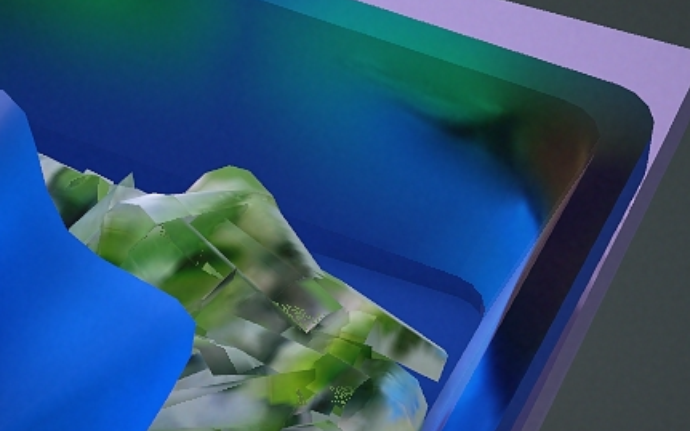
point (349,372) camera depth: 0.632 m
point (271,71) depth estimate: 0.752 m
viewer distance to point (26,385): 0.535 m
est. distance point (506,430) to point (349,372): 0.053 m
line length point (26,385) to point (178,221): 0.139 m
